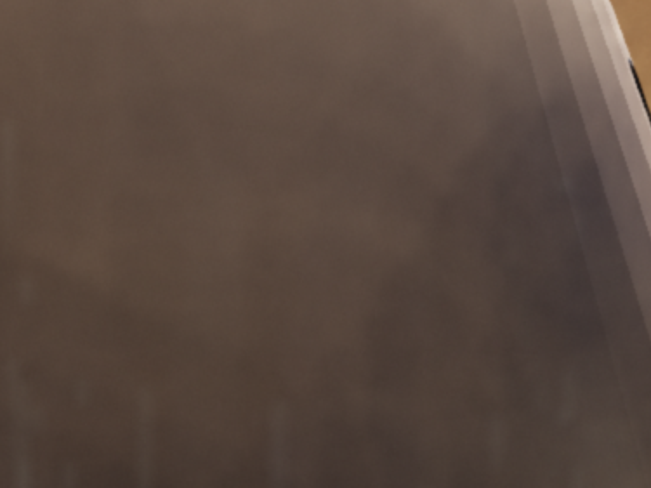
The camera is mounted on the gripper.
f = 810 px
From where the picture was taken, the spot at <613, 91> is about 7 centimeters away.
Looking through the camera, the spot at <572, 26> is about 7 centimeters away.
The image puts the spot at <183, 9> at a depth of 6 centimeters.
The camera is separated from the spot at <426, 6> by 6 centimeters.
The image puts the spot at <466, 391> at a depth of 5 centimeters.
The spot at <16, 299> lies at roughly 5 centimeters from the camera.
The z-distance from the camera to the spot at <624, 141> is 6 centimeters.
